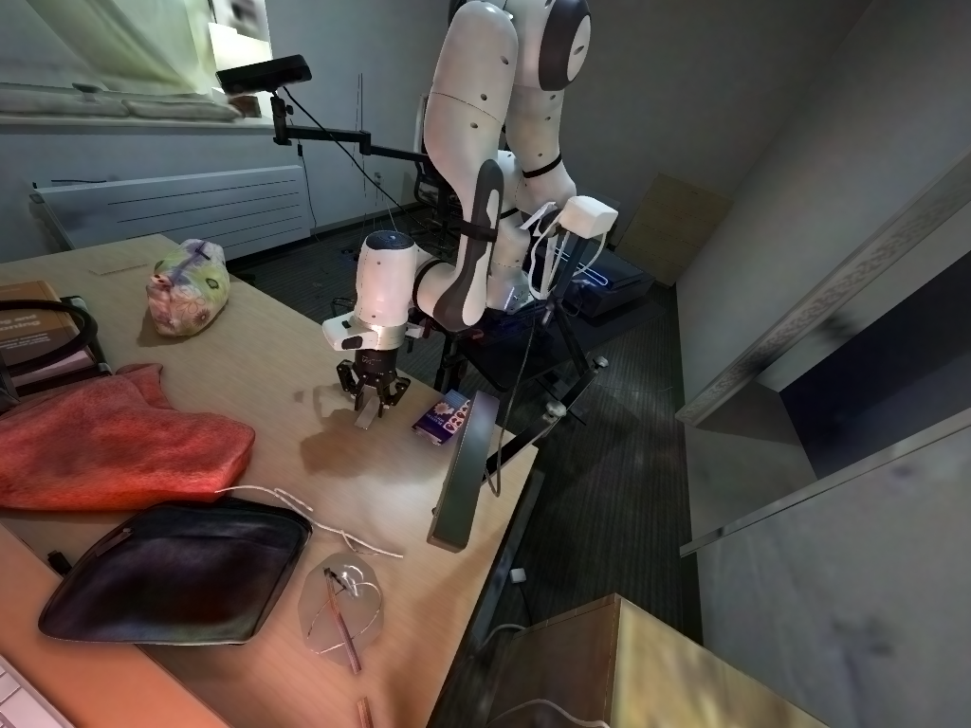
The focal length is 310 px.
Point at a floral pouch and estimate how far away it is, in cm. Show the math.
Position in the image: (183, 273)
Edge pixels: (147, 297), (229, 278)
Span in the image = √((229 − 147)² + (297 − 278)²) = 84 px
True span ≈ 17.2 cm
Depth = focal length × true span ÷ span in the image = 310 × 17.2 ÷ 84 = 63.5 cm
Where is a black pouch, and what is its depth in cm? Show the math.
Position in the image: (124, 575)
Edge pixels: (173, 644), (178, 500)
Span in the image = √((178 − 173)² + (644 − 500)²) = 144 px
True span ≈ 17.2 cm
Depth = focal length × true span ÷ span in the image = 310 × 17.2 ÷ 144 = 37.0 cm
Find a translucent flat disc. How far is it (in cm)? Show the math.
Position in the image: (352, 595)
Edge pixels: (306, 577), (373, 639)
Span in the image = √((373 − 306)² + (639 − 577)²) = 91 px
True span ≈ 12.6 cm
Depth = focal length × true span ÷ span in the image = 310 × 12.6 ÷ 91 = 42.9 cm
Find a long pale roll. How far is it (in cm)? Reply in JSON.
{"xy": [79, 106], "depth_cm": 125.1}
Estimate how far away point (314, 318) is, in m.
1.889
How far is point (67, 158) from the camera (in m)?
1.280
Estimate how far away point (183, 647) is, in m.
0.370
